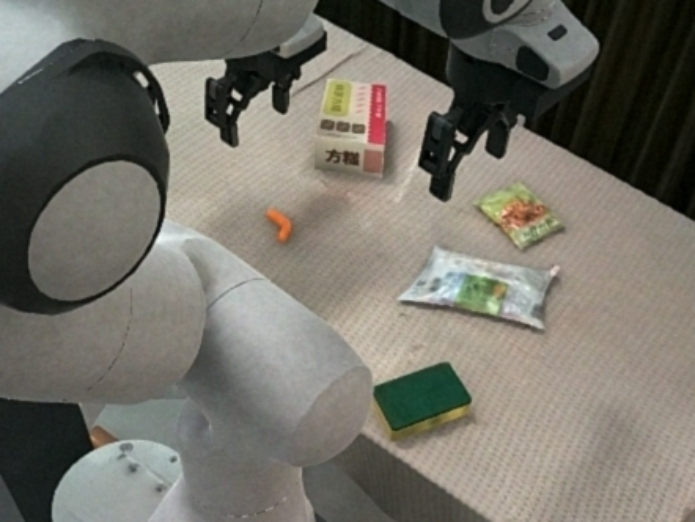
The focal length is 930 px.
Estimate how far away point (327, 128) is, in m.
1.338
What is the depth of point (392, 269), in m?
1.271
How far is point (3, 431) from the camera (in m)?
1.258
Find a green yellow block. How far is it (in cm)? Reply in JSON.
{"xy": [433, 408], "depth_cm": 110.7}
